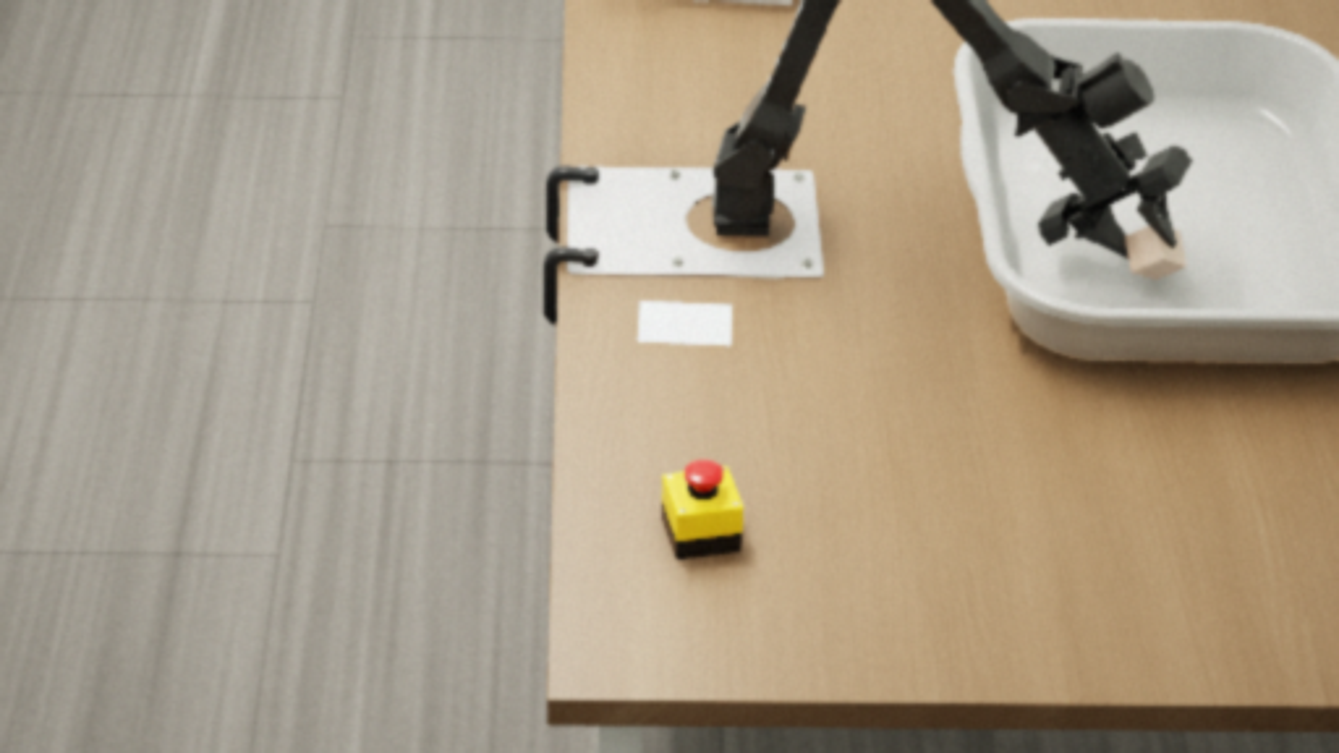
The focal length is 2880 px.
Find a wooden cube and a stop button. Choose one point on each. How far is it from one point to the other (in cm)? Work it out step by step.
Wooden cube: pixel (1144, 241), depth ≈ 321.3 cm
Stop button: pixel (717, 526), depth ≈ 284.2 cm
Gap in the image plane ≈ 56.6 cm
Depth gap = 321.3 - 284.2 = 37.1 cm
Straight-line distance = √(gap in the image plane² + depth gap²) = √(56.6² + 37.1²) = 67.7 cm
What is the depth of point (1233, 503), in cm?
295.4
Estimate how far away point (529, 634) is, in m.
3.864
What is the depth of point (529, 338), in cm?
439.7
